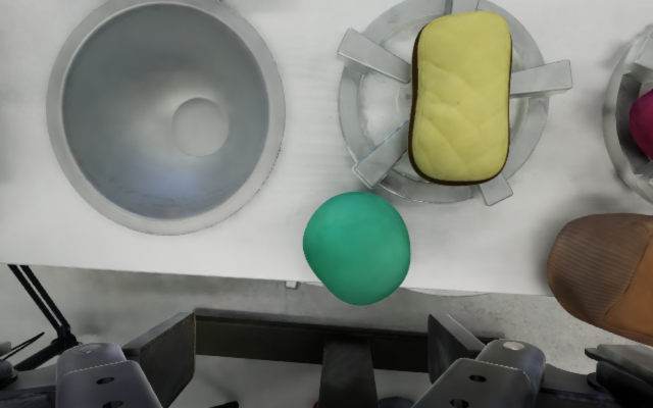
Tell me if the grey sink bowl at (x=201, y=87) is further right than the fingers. no
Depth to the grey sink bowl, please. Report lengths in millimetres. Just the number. 310
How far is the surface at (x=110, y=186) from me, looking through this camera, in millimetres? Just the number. 272
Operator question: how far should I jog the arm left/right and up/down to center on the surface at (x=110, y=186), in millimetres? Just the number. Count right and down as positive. [-153, -65]
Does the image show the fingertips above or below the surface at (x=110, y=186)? below
